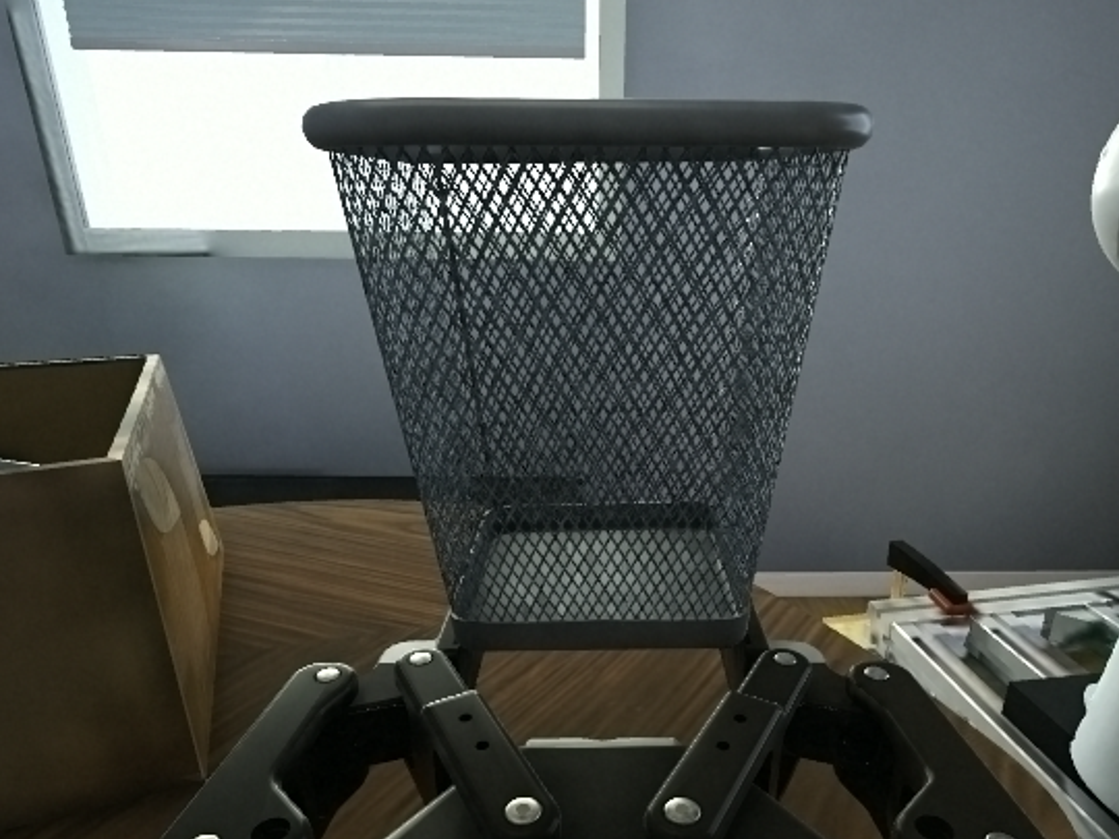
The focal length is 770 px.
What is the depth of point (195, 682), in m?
0.255
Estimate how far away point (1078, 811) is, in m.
0.472
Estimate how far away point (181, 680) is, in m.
0.235
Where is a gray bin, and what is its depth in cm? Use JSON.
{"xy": [589, 558], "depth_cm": 21.9}
